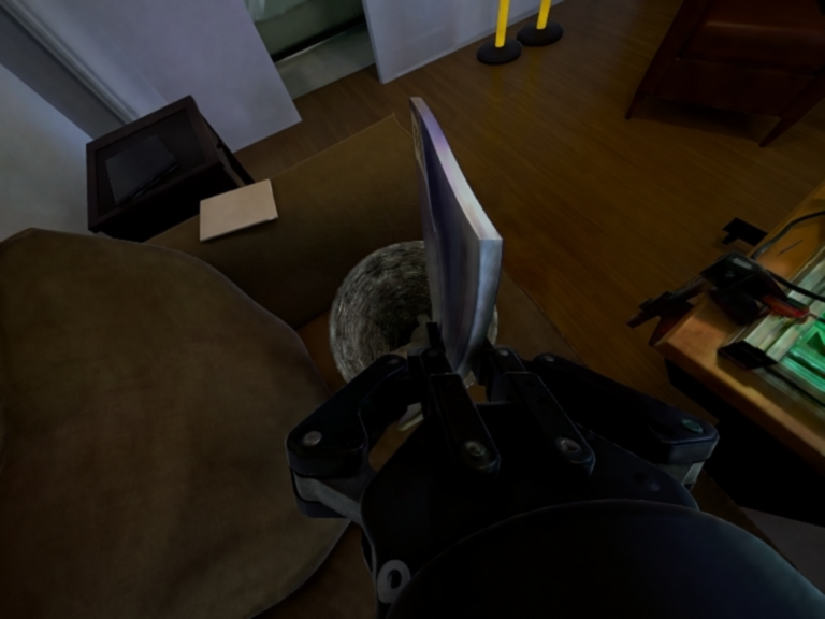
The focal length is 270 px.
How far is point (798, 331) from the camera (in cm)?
32.8
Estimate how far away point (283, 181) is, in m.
0.681
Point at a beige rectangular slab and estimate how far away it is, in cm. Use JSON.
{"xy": [227, 212], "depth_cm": 63.8}
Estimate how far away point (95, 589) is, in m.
0.268
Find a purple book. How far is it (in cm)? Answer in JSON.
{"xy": [461, 271], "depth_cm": 12.5}
